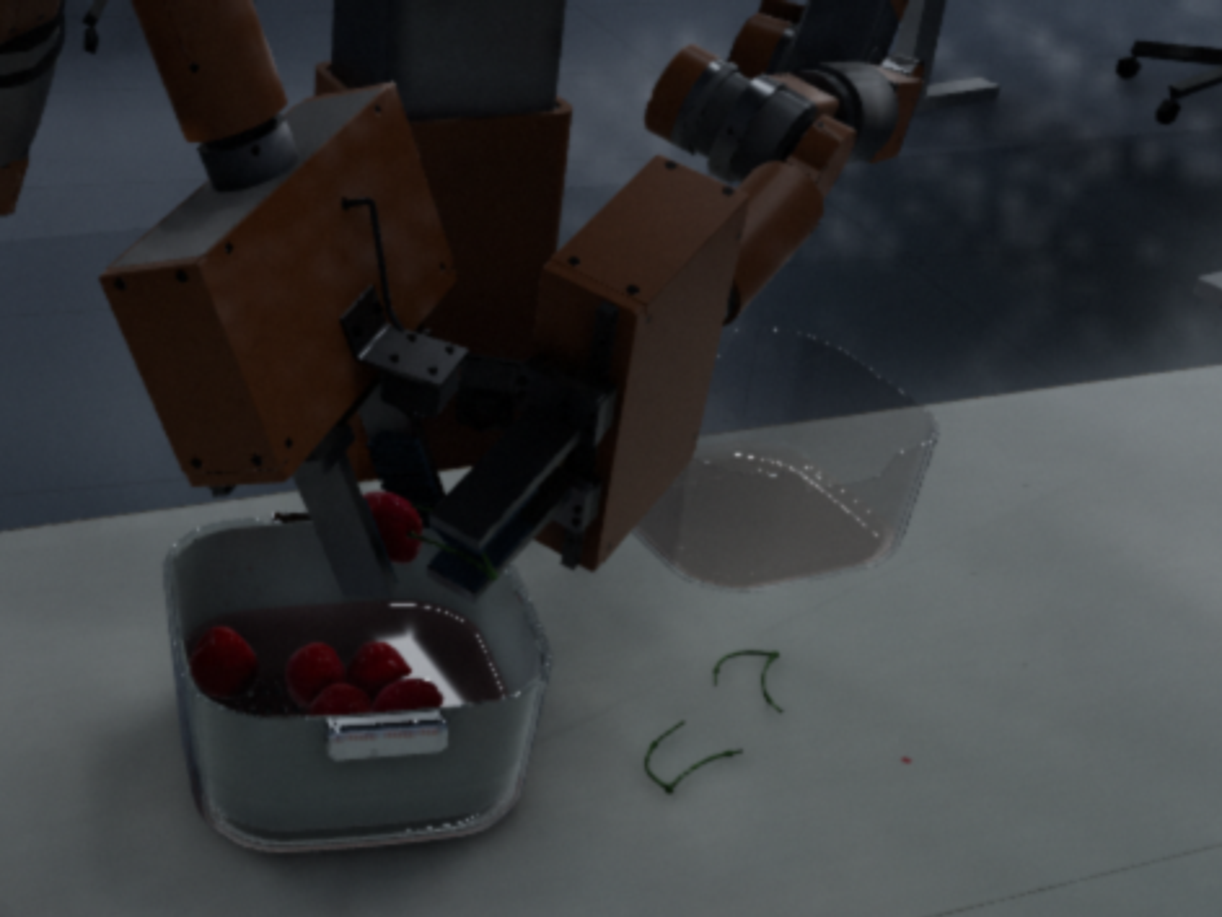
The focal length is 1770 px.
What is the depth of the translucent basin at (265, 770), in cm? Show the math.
Physical size ~ 14.6 cm
Edges: (176, 685), (546, 685)
Size in pixels = 546 - 176 = 370 px
Distance from the camera = focal length * physical size / size in pixels = 1770 * 14.6 / 370 = 69.8 cm
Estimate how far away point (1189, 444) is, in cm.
107.7
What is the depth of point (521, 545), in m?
0.72
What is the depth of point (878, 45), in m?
1.11
